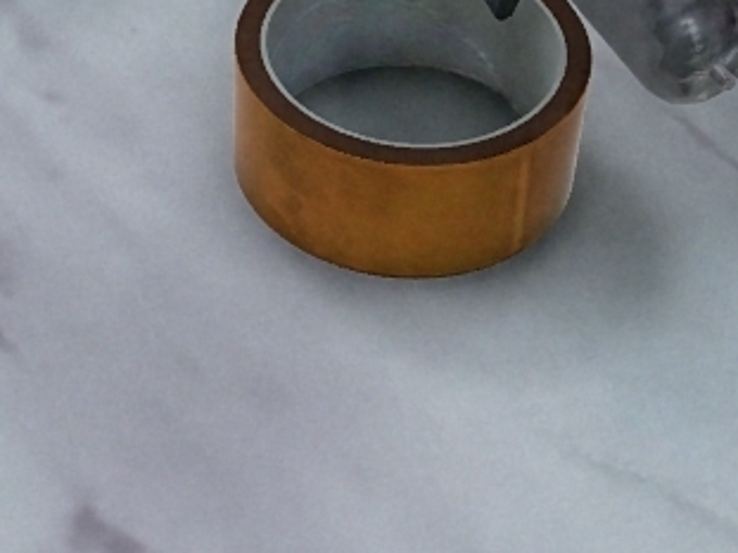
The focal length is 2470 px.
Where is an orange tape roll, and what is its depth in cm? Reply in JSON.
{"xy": [309, 3], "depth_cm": 68.7}
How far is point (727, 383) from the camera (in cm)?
64.2
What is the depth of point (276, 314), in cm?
65.3
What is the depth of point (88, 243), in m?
0.668
